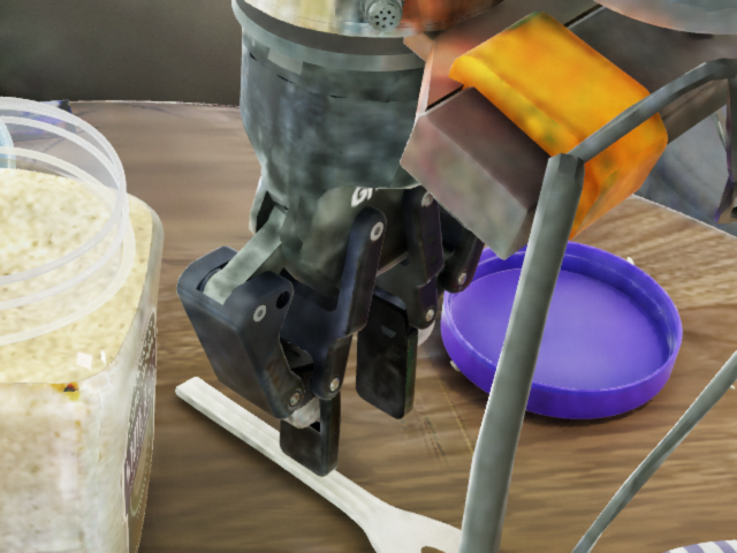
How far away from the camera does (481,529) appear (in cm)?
42.1

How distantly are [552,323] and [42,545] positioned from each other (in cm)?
26.1

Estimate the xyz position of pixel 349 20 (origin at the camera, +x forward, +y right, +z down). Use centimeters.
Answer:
(49.3, -0.5, -6.8)

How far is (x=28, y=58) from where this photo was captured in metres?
1.876

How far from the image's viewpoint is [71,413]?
1.694 ft

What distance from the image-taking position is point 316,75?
512 mm

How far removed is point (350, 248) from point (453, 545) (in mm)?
134

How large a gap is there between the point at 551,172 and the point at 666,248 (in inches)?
13.83

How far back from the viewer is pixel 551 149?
462mm

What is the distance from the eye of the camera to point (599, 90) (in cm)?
46.9

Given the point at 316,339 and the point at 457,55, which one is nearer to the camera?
the point at 457,55

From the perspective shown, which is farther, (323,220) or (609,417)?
(609,417)

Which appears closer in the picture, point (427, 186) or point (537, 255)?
point (537, 255)

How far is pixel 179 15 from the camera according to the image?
1.846 meters

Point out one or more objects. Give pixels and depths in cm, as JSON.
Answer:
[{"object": "off-white spoon", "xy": [364, 510], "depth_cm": 64.9}]

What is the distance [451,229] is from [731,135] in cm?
18.7

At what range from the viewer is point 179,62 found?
6.186 feet

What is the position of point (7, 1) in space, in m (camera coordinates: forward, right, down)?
(1.828, -0.357, -0.271)
